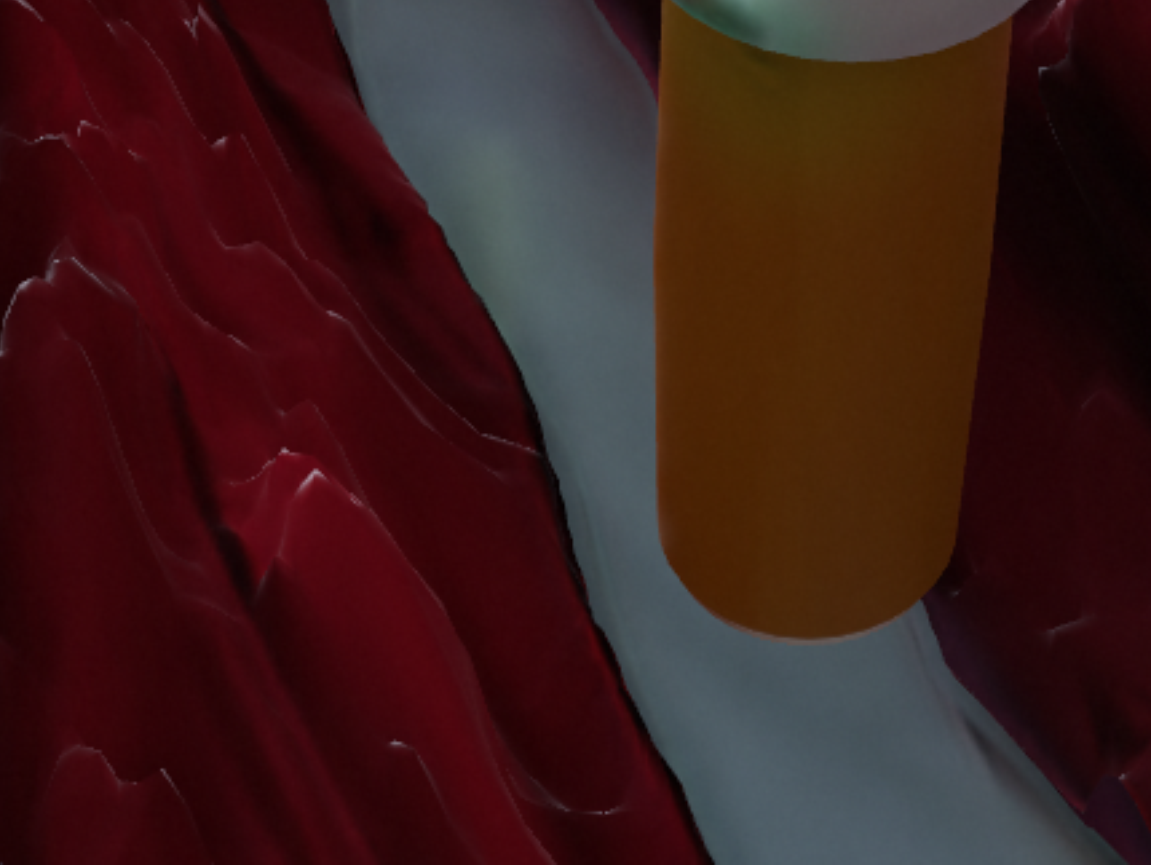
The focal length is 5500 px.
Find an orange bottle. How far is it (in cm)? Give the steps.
Pixel: (774, 405)
Endpoints: (656, 315), (982, 335)
Span in the image = sqrt((982 - 656)^2 + (335 - 315)^2) = 327 px
Actual span: about 5.6 cm
Depth = focal length * actual span / span in the image = 5500 * 5.6 / 327 = 94.2 cm
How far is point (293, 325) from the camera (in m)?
1.032
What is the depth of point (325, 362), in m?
1.026
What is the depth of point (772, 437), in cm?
93.8
